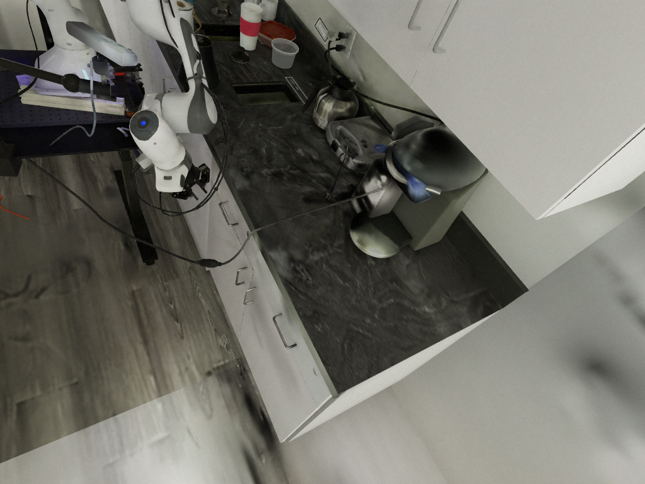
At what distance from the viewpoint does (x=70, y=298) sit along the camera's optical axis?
163.2 cm

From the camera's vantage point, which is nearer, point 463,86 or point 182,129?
point 463,86

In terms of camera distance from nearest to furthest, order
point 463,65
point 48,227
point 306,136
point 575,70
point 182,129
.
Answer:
1. point 575,70
2. point 463,65
3. point 182,129
4. point 306,136
5. point 48,227

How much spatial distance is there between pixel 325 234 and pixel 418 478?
3.944 ft

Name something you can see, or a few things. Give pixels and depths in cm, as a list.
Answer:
- clear plastic tub (279, 51): 153.1 cm
- white cup (249, 36): 155.7 cm
- steel coffee carafe (337, 99): 132.4 cm
- kitchen cabinet (270, 350): 124.2 cm
- dark grey appliance (429, 159): 92.6 cm

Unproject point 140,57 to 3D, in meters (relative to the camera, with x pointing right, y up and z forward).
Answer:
(-0.991, 1.002, 2.017)

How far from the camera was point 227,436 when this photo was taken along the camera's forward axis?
58.36 inches

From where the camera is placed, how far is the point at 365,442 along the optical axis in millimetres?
1609

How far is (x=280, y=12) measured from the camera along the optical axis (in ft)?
5.895

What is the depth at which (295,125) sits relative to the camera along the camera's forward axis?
138.2 cm

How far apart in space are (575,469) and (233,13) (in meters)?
2.204

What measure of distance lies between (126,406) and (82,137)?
3.320 ft

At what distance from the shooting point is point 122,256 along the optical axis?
181.2cm

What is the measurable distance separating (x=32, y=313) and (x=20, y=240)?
39.8 centimetres

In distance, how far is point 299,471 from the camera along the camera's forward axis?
1.477 metres

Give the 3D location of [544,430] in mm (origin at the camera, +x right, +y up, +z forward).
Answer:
(673, -572, 1124)

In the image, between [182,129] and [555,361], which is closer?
[182,129]

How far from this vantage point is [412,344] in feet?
3.161
